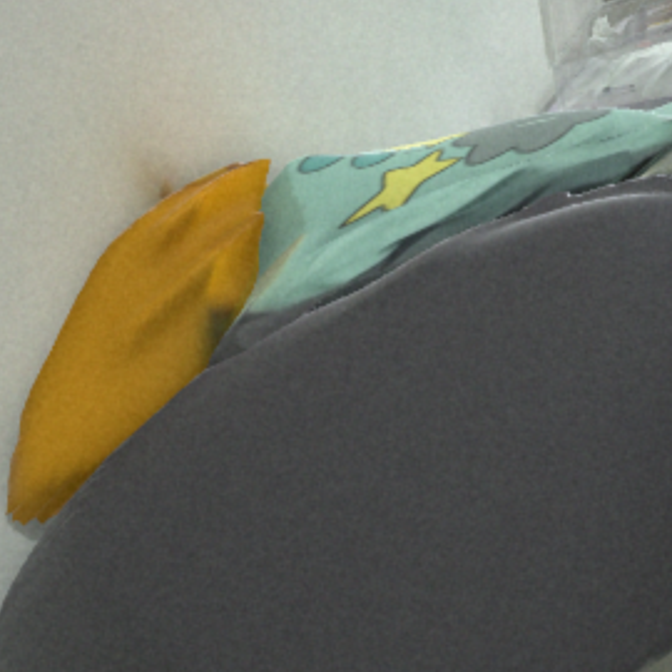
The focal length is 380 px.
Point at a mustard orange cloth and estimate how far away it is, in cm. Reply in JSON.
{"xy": [197, 289], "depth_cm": 17.3}
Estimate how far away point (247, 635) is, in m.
0.09
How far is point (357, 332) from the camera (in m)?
0.12
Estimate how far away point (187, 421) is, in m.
0.14
